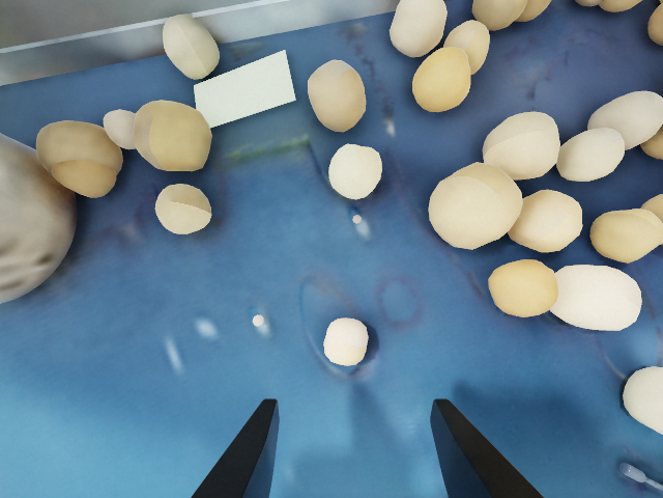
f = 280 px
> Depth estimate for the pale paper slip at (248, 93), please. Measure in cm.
16.1
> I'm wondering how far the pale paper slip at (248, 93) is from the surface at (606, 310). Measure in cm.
20.3
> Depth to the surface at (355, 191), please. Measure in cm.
13.8
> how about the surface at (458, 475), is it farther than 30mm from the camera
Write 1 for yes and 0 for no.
1
